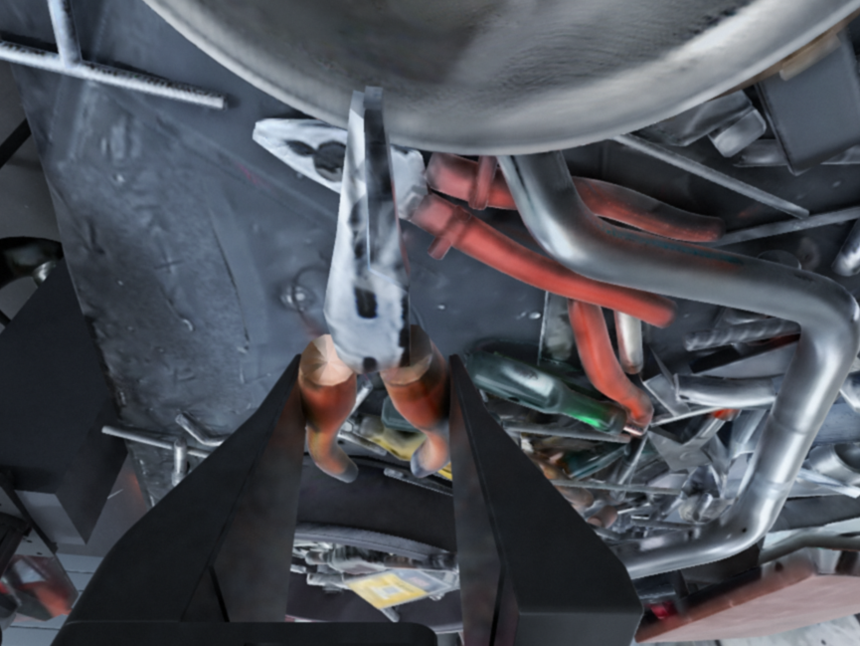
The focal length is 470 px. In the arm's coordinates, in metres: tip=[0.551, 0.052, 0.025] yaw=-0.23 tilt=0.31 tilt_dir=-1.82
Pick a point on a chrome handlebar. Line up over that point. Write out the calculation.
Chrome handlebar: pixel (822, 328)
Where the gripper would land: (390, 209)
Gap right in the image ≈ 0.191 m
Gap up in the image ≈ -0.035 m
Image right, in the arm's axes = (cos(yaw), sin(yaw)) = (cos(-0.23), sin(-0.23)) = (0.974, -0.228)
Image up, in the arm's axes = (-sin(yaw), cos(yaw)) = (0.228, 0.974)
Move = gap right · image right + gap up · image up = 0.191 · (0.974, -0.228) + (-0.035) · (0.228, 0.974) = (0.178, -0.078) m
Goal = tip + move = (0.551, 0.052) + (0.178, -0.078) = (0.729, -0.026) m
Length of the move = √(0.178² + (-0.078)²) = 0.194 m
Lined up already (within 0.02 m)? 0.194 ≥ 0.02, so no
